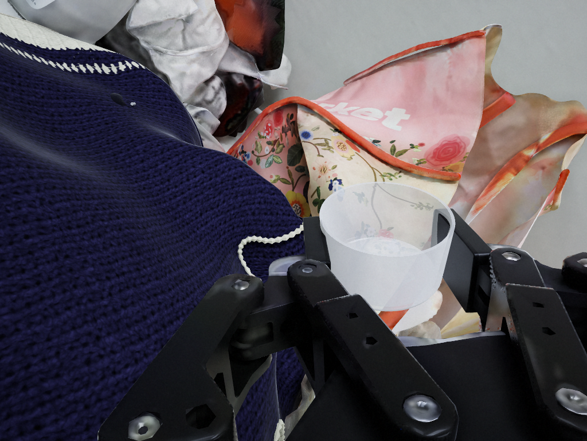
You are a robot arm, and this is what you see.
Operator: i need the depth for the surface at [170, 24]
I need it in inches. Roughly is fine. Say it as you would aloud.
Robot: Twenty-three inches
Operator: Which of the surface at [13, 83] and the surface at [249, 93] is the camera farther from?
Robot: The surface at [249, 93]
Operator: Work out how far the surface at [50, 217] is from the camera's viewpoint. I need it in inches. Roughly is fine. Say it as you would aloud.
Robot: Eleven inches
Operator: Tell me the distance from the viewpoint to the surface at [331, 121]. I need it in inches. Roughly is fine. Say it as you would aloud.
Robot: Twenty inches
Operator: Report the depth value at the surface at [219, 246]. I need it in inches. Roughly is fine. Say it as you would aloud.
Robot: Seventeen inches
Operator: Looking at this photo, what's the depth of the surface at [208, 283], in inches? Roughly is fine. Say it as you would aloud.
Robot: Fifteen inches
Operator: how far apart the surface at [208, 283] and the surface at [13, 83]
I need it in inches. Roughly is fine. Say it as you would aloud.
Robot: Ten inches
